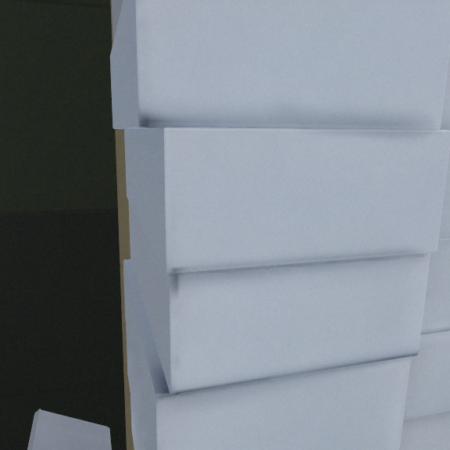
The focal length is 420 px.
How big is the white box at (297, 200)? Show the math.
Physical size: about 12.3 cm
Opposite edges: (128, 200), (443, 200)
Apparent size = 443 - 128 = 315 px
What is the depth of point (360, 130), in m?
0.129
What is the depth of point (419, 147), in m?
0.135
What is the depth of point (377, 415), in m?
0.160
